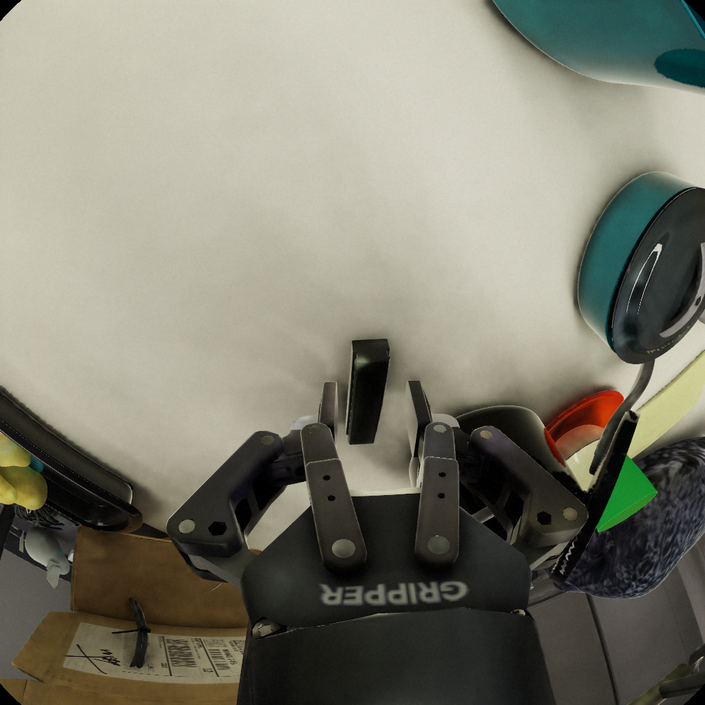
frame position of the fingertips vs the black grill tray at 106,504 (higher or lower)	Higher.
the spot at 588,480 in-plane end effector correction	Right 0.214m and down 0.118m.
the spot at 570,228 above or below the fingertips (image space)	Above.
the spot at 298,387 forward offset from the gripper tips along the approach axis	0.011m.
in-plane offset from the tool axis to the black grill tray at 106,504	Left 0.292m and down 0.181m.
